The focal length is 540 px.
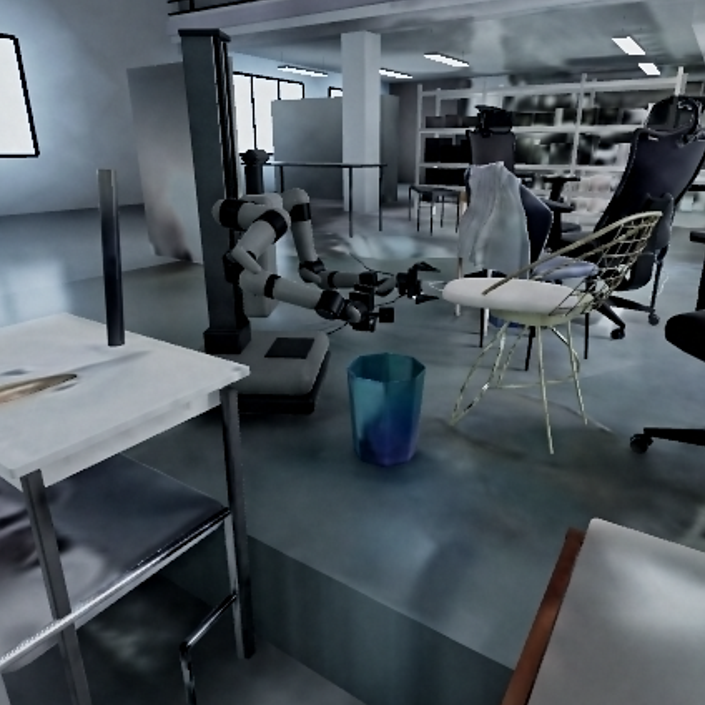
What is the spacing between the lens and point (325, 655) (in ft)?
4.292

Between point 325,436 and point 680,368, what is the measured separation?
1626 millimetres

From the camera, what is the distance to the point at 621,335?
8.599ft

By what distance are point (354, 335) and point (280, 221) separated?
121.1 centimetres

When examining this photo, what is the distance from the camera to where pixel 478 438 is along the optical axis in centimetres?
176.1

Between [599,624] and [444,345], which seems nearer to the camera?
[599,624]

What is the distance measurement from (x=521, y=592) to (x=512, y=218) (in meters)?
1.352

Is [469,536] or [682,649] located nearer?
[682,649]

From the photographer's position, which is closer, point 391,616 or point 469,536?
point 391,616

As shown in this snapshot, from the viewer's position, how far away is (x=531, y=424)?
1840 mm

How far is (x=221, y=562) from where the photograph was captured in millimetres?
1451

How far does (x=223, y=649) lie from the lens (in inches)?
55.95

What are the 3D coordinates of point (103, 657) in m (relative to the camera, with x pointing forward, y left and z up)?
(1.410, 0.627, -0.771)

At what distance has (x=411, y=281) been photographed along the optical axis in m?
1.769

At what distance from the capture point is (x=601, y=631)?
606mm

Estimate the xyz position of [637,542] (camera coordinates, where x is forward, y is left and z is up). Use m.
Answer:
(0.738, -0.397, -0.265)

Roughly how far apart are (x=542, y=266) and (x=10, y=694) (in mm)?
2119
